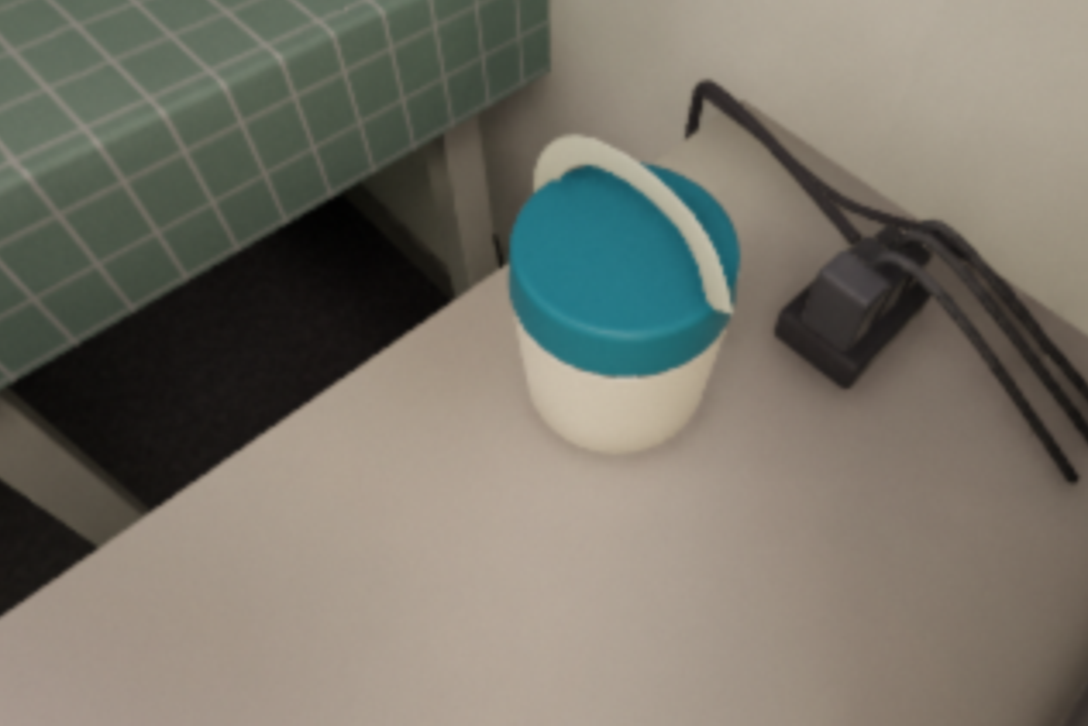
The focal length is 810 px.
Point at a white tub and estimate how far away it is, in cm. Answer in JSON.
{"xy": [659, 321], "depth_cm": 32.9}
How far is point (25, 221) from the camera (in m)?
0.469
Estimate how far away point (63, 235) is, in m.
0.491
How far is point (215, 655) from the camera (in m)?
0.347
